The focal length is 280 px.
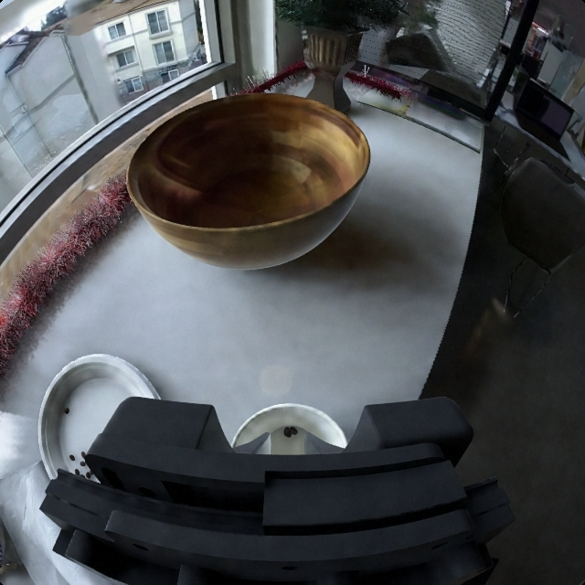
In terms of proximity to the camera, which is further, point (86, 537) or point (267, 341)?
point (267, 341)

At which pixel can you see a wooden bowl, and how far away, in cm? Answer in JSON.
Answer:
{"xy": [267, 148], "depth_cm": 44.5}

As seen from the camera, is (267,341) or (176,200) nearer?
(267,341)

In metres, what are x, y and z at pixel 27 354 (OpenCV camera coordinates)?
(-0.435, 0.102, 0.314)

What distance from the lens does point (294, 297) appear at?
0.37 meters

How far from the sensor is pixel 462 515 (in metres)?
0.02

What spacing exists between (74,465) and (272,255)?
1.251 ft

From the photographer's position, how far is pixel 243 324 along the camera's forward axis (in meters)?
0.35

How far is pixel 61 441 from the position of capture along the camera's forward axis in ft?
0.85

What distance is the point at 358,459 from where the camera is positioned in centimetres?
3.6

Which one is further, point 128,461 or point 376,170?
point 376,170

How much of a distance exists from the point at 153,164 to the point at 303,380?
355 mm

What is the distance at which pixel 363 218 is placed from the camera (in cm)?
43.7

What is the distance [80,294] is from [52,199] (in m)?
0.29

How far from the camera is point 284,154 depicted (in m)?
0.45

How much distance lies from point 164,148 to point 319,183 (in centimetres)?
24.8

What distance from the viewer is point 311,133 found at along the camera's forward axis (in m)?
0.40

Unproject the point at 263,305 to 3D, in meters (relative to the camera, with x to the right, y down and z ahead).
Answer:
(-0.037, 0.017, 0.363)
